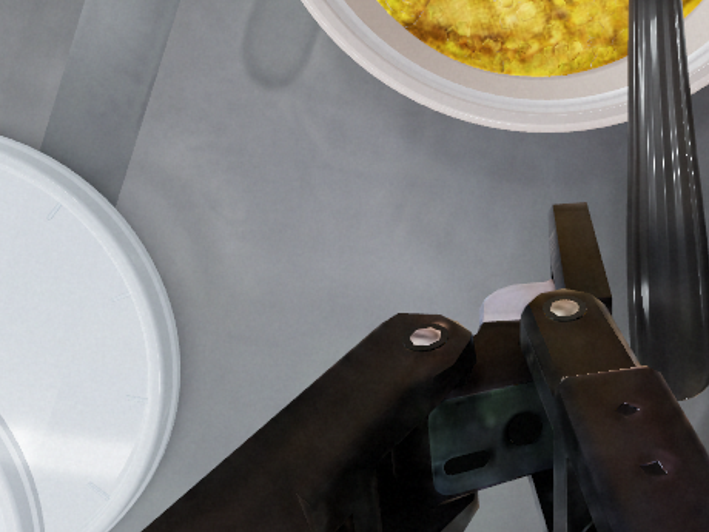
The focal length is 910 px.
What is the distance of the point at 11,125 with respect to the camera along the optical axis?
0.783 feet

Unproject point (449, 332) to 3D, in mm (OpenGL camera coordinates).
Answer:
(12, -8, -118)

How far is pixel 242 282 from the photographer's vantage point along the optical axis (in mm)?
238

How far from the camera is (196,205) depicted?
0.236 meters

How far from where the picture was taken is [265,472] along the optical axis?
0.317 feet

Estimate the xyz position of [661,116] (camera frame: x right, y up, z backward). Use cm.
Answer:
(5.9, 2.9, -16.8)

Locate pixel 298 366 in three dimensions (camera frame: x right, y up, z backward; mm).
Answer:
(-13, -25, -241)

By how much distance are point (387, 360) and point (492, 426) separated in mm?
17

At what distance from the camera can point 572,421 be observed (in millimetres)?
93

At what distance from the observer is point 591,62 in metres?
0.206

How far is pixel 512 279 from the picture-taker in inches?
8.94

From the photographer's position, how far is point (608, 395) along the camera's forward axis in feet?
0.308

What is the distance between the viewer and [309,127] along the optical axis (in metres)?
0.227
